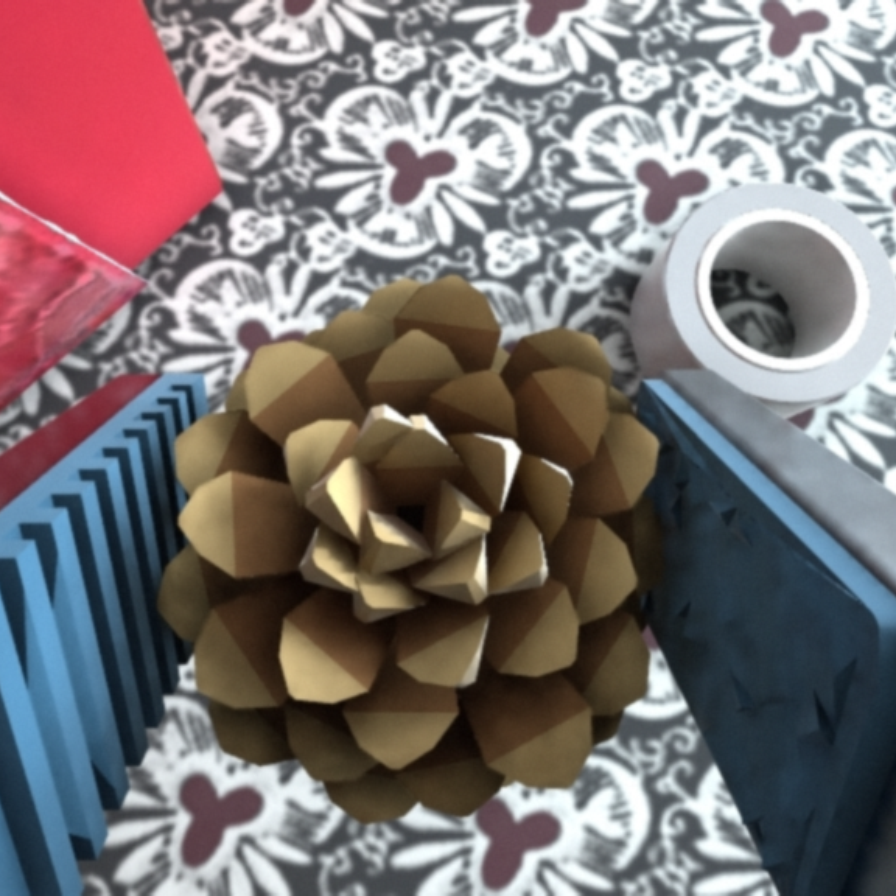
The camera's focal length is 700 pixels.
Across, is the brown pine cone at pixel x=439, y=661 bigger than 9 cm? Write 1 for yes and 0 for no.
0
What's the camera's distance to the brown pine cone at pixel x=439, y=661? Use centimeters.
about 4.7 cm
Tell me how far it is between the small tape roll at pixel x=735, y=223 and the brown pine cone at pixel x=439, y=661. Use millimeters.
about 102 mm
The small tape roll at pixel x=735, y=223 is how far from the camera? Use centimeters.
about 11.8 cm
